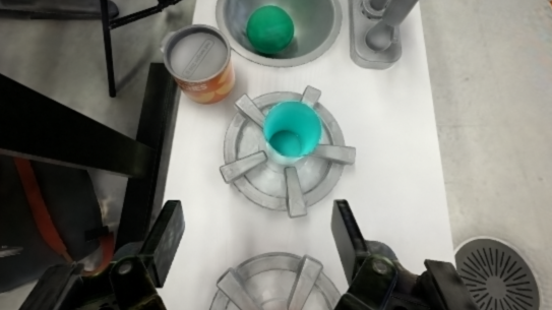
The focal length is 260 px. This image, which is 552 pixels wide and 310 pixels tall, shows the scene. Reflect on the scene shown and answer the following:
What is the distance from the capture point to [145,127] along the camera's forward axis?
0.694 metres

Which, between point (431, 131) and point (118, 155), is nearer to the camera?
point (431, 131)

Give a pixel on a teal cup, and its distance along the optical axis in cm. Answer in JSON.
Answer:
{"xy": [301, 132], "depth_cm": 26.0}

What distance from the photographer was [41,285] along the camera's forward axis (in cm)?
9.1

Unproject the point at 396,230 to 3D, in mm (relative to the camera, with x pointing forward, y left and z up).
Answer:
(277, -124, -75)

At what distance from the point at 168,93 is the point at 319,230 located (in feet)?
2.062

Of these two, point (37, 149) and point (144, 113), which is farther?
point (144, 113)

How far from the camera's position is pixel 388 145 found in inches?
11.57

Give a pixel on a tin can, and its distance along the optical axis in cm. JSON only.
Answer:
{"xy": [209, 90], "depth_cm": 25.6}

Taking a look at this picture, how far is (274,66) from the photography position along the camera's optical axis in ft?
0.988

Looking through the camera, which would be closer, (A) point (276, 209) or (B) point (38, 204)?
(A) point (276, 209)

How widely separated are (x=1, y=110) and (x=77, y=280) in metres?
0.305

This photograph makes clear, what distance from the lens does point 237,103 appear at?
264mm

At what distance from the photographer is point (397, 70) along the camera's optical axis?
1.028 feet

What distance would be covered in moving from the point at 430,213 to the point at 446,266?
0.207 metres

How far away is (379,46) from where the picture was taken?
11.37 inches

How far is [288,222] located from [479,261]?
2.344ft

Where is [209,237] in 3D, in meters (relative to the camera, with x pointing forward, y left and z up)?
(0.264, 0.067, -0.081)

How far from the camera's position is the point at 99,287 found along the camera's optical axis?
10.1 cm

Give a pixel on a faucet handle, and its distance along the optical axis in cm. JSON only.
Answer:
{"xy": [379, 40], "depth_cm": 28.2}
